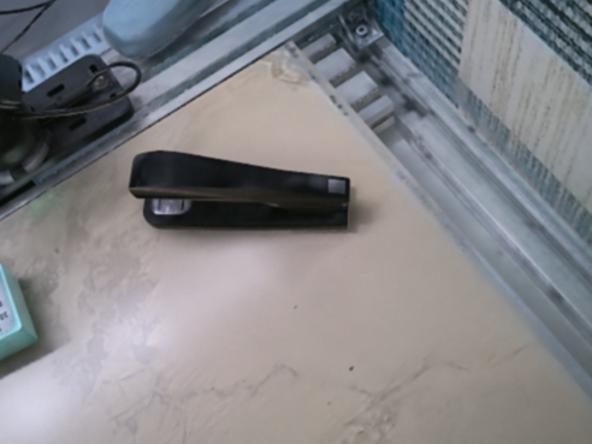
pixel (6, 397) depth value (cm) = 54
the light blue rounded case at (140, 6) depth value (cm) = 64
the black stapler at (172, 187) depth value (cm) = 53
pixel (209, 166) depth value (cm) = 54
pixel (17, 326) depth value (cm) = 53
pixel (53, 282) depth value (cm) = 58
